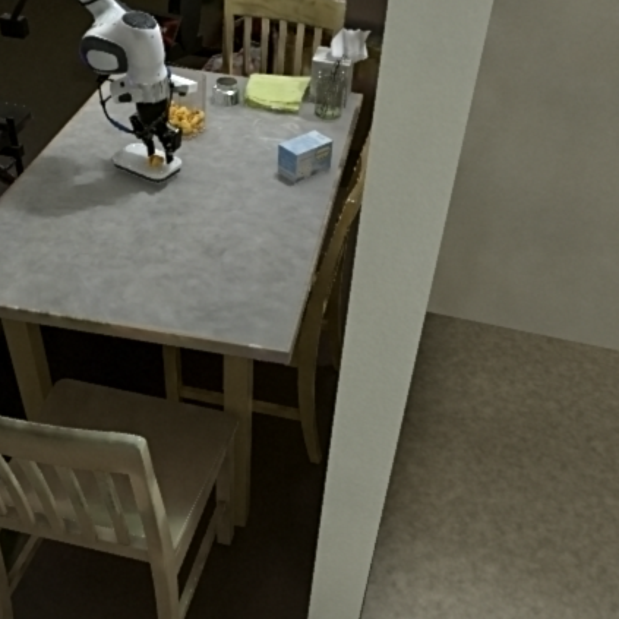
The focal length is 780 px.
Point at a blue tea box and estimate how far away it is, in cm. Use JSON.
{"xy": [308, 163], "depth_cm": 196.4}
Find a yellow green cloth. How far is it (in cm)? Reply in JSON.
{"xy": [271, 94], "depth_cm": 228.6}
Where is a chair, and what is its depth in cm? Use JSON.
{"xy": [104, 490], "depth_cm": 128.0}
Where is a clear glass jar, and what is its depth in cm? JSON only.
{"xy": [325, 111], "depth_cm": 220.8}
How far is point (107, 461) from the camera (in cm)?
117.8
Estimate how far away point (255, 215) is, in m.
1.845
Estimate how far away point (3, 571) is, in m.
1.637
